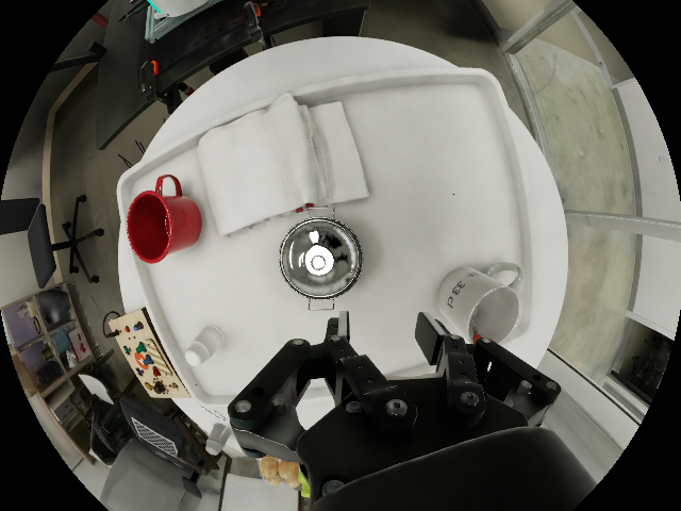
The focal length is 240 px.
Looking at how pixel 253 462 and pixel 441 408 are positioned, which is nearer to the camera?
pixel 441 408

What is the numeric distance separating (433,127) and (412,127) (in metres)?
0.032

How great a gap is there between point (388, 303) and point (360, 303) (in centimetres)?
4.0

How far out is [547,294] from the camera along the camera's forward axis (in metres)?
0.329

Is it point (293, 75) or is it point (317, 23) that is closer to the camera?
point (293, 75)

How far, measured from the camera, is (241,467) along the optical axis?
0.954 m

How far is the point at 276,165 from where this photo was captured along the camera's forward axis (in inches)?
10.57

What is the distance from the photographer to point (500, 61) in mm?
850

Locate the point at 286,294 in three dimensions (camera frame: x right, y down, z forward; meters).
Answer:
(-0.074, 0.054, 0.319)

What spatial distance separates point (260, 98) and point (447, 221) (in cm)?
31.8

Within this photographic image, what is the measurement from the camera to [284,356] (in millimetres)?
97

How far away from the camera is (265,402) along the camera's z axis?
68mm

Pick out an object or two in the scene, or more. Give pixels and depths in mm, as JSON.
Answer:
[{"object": "white folded cloth", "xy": [284, 139], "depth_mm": 250}, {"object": "white mug", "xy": [500, 296], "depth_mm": 264}, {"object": "red mug", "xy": [178, 220], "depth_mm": 240}, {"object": "silver pot lid", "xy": [318, 263], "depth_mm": 256}, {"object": "wooden busy board", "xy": [162, 384], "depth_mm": 332}, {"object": "small white shaker", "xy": [205, 339], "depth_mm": 296}]

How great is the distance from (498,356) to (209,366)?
0.431 meters

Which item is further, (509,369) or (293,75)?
(293,75)

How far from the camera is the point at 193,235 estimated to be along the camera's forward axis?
28.2cm

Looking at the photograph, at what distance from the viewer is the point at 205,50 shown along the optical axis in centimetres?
24.4

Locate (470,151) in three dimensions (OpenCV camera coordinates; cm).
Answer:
(18.8, -14.9, 28.4)
